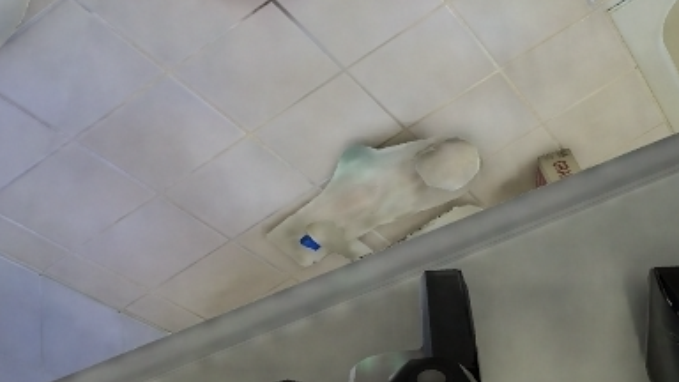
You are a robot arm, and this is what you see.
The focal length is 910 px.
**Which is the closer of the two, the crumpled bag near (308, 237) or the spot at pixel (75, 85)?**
spot at pixel (75, 85)

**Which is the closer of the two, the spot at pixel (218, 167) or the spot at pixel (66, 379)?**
spot at pixel (66, 379)

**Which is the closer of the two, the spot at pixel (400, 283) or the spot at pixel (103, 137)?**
spot at pixel (400, 283)

